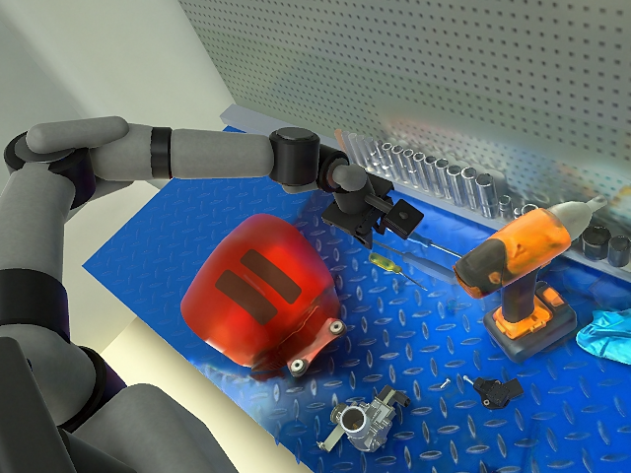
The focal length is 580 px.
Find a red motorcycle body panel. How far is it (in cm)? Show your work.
Position in the image: (283, 306)
Edge pixels: (213, 249), (319, 354)
Size in pixels = √((319 - 213)² + (354 - 249)²) = 149 px
Actual size ≈ 23.0 cm
Distance = focal length · actual size / size in pixels = 580 · 23.0 / 149 = 89.5 cm
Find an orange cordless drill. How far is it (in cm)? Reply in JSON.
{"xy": [531, 324], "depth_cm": 77.4}
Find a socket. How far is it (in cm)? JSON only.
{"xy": [445, 184], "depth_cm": 96.4}
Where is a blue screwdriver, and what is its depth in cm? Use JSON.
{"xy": [426, 240], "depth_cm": 97.4}
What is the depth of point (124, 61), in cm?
178.7
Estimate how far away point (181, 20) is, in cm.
129.8
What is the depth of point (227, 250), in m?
0.89
